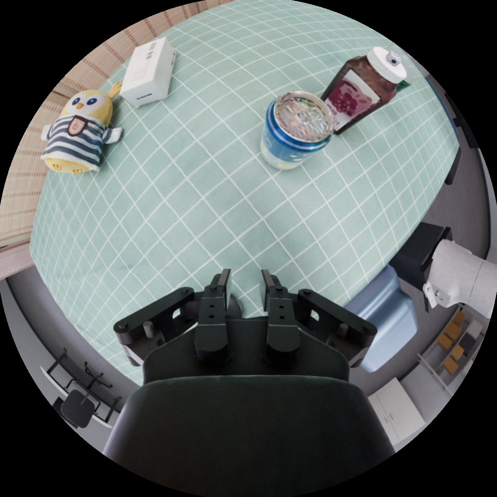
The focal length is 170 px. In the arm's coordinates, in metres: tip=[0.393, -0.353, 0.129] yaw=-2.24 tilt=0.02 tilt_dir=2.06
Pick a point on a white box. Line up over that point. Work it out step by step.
White box: pixel (155, 85)
Where the gripper would land: (246, 249)
Error right in the picture ≈ -0.139 m
Error up in the picture ≈ 0.258 m
Picture right, in the arm's axes = (cos(yaw), sin(yaw)) = (cos(-2.24), sin(-2.24)) = (-0.620, -0.784)
Picture up, in the arm's axes = (-sin(yaw), cos(yaw)) = (0.784, -0.620)
Move = error right × picture right + error up × picture up = -0.139 × (-0.620, -0.784) + 0.258 × (0.784, -0.620) = (0.288, -0.051) m
Target = tip + move = (0.393, -0.353) + (0.288, -0.051) = (0.681, -0.404) m
Distance to move = √(0.288² + (-0.051)²) = 0.292 m
Lined up already (within 0.02 m)? 0.292 ≥ 0.02, so no
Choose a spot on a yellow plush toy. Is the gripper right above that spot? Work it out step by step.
Yellow plush toy: pixel (91, 135)
Where the gripper would land: (246, 249)
Error right in the picture ≈ -0.237 m
Error up in the picture ≈ 0.190 m
Picture right, in the arm's axes = (cos(yaw), sin(yaw)) = (cos(-2.24), sin(-2.24)) = (-0.620, -0.784)
Picture up, in the arm's axes = (-sin(yaw), cos(yaw)) = (0.784, -0.620)
Move = error right × picture right + error up × picture up = -0.237 × (-0.620, -0.784) + 0.190 × (0.784, -0.620) = (0.296, 0.068) m
Target = tip + move = (0.393, -0.353) + (0.296, 0.068) = (0.689, -0.285) m
Distance to move = √(0.296² + 0.068²) = 0.304 m
Lined up (within 0.02 m)? 0.304 ≥ 0.02, so no
